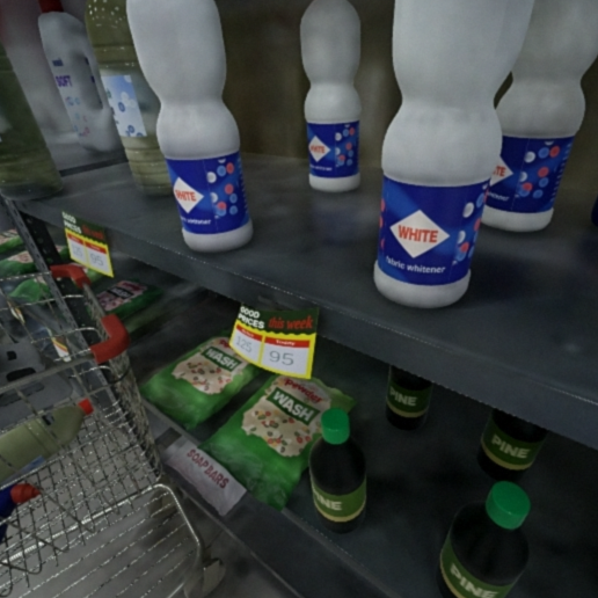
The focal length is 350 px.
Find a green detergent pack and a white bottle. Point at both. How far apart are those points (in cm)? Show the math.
Green detergent pack: pixel (203, 393), depth ≈ 64.7 cm
White bottle: pixel (443, 24), depth ≈ 15.3 cm
Gap across the image ≈ 37.4 cm
Depth gap = 64.7 − 15.3 = 49.4 cm
Straight-line distance = √(gap across the image² + depth gap²) = √(37.4² + 49.4²) = 62.0 cm
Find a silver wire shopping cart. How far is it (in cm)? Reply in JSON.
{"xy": [199, 580], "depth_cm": 77.7}
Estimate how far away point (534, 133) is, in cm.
28.4
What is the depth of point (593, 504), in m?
0.497
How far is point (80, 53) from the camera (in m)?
0.678
